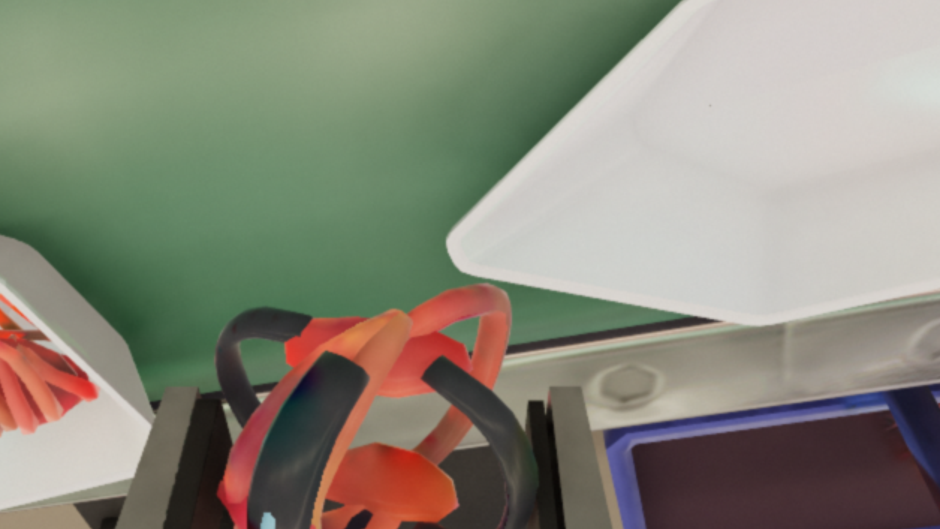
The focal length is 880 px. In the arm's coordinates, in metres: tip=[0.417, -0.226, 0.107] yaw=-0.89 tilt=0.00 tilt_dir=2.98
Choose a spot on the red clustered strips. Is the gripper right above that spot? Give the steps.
Red clustered strips: at (15, 385)
Where the gripper would land: (399, 81)
Gap right in the image ≈ -0.094 m
Gap up in the image ≈ -0.075 m
Image right, in the arm's axes = (cos(yaw), sin(yaw)) = (cos(-0.89), sin(-0.89)) = (0.629, -0.777)
Image up, in the arm's axes = (-sin(yaw), cos(yaw)) = (0.777, 0.629)
Move = gap right × image right + gap up × image up = -0.094 × (0.629, -0.777) + (-0.075) × (0.777, 0.629) = (-0.117, 0.026) m
Target = tip + move = (0.417, -0.226) + (-0.117, 0.026) = (0.300, -0.200) m
Length of the move = √((-0.117)² + 0.026²) = 0.120 m
Lined up (within 0.02 m)? 0.120 ≥ 0.02, so no
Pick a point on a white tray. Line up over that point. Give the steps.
White tray: at (747, 119)
Where the gripper would land: (399, 81)
Gap right in the image ≈ 0.071 m
Gap up in the image ≈ -0.007 m
Image right, in the arm's axes = (cos(yaw), sin(yaw)) = (cos(-0.89), sin(-0.89)) = (0.629, -0.777)
Image up, in the arm's axes = (-sin(yaw), cos(yaw)) = (0.777, 0.629)
Move = gap right × image right + gap up × image up = 0.071 × (0.629, -0.777) + (-0.007) × (0.777, 0.629) = (0.039, -0.060) m
Target = tip + move = (0.417, -0.226) + (0.039, -0.060) = (0.456, -0.286) m
Length of the move = √(0.039² + (-0.060)²) = 0.072 m
Lined up before the move (within 0.02 m)? 0.072 ≥ 0.02, so no
